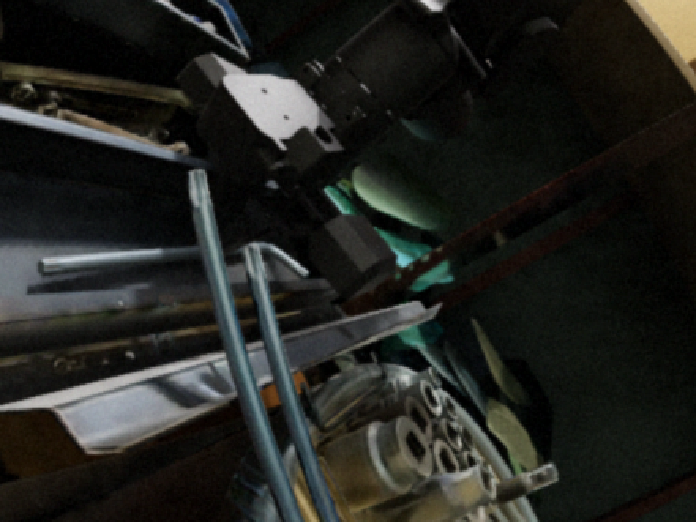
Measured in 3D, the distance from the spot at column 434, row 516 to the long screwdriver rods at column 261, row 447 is 11.1 centimeters.
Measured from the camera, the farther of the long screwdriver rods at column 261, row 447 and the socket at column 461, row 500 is the socket.
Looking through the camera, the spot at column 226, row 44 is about 45.4 centimeters away.
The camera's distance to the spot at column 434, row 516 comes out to 19.3 centimeters.
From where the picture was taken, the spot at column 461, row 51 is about 27.9 centimeters away.
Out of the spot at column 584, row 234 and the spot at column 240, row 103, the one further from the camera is the spot at column 584, row 234.
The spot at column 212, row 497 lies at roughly 19.6 centimeters from the camera.
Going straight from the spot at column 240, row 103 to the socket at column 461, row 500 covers 20.5 centimeters.
